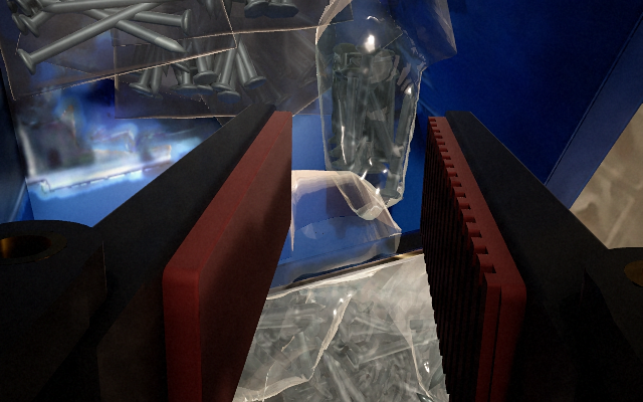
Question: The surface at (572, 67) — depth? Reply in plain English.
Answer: The camera is separated from the surface at (572, 67) by 131 mm.

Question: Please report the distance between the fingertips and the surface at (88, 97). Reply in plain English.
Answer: The surface at (88, 97) sits 135 mm from the gripper's fingertips.

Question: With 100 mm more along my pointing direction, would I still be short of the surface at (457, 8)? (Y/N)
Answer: N

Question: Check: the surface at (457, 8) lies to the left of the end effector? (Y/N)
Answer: N

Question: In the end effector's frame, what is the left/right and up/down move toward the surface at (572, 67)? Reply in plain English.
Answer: Aligning the claw with the surface at (572, 67) in the end effector's frame takes 39 mm right and 17 mm up.

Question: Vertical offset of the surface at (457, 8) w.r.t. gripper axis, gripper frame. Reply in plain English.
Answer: On the wrist cam picture, the surface at (457, 8) is away from where the fingers aim, vertically, by 25 mm up.

